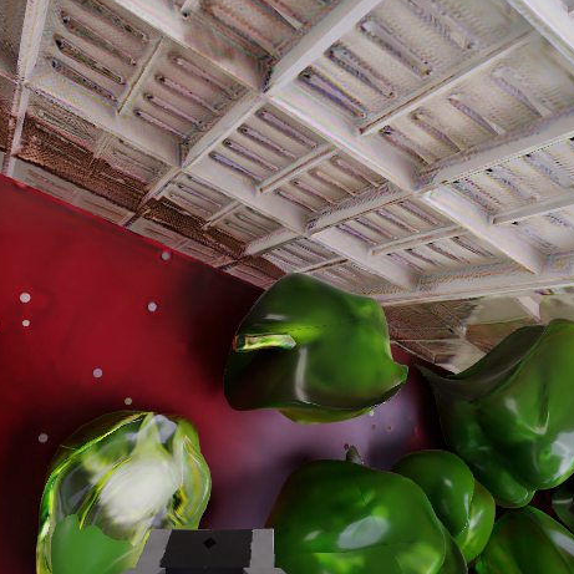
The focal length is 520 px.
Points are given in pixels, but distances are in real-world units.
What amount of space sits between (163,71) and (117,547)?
0.197 metres

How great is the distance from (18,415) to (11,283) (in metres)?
0.056

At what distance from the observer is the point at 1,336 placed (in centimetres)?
21.9

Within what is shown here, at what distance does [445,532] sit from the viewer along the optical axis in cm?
25.9

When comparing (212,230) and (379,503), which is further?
(212,230)

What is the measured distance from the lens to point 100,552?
219mm

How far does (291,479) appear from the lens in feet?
0.864

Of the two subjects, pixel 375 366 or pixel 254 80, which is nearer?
pixel 254 80

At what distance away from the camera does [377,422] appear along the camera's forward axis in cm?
31.0

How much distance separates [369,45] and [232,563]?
0.145 m

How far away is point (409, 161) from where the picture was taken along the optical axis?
0.684 ft

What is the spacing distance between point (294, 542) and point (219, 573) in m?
0.128

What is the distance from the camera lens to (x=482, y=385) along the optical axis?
31.2 cm

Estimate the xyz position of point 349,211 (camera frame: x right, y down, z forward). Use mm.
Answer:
(29, -36, 246)

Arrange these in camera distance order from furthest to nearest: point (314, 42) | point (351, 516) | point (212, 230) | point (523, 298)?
point (523, 298) > point (212, 230) > point (351, 516) > point (314, 42)

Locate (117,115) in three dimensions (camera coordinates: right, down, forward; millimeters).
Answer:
(-76, -77, 229)

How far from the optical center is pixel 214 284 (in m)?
0.270

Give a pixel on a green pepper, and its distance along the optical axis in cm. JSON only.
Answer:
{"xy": [553, 414], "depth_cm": 28.4}
